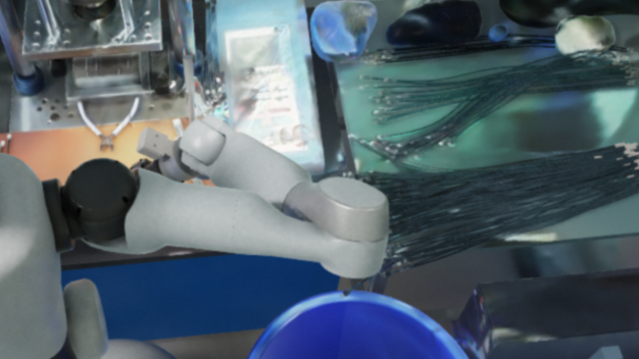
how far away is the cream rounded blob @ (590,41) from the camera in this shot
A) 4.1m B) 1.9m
B
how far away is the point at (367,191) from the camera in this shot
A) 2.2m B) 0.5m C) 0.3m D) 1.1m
D
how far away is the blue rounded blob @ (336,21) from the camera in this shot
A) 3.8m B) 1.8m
B
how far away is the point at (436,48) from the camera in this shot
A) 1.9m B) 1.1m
A
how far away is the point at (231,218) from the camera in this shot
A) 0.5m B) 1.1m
B
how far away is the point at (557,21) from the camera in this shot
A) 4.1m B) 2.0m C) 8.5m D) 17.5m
B
